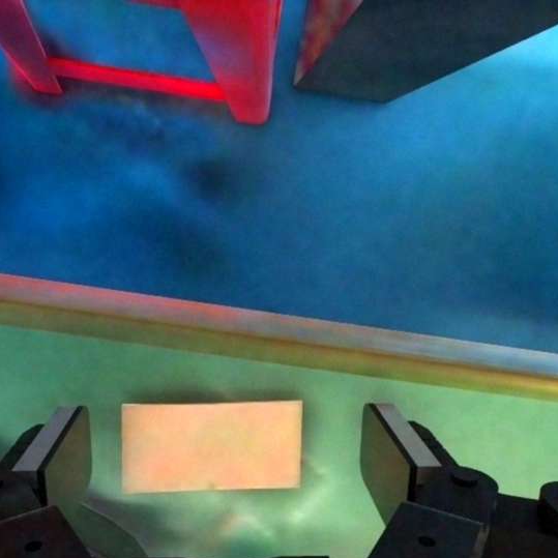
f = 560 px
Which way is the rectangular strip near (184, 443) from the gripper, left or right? left
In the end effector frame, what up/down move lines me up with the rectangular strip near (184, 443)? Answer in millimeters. 5 down
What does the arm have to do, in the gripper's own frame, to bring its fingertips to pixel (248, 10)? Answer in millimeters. 22 to the right, 195 up, 351 forward
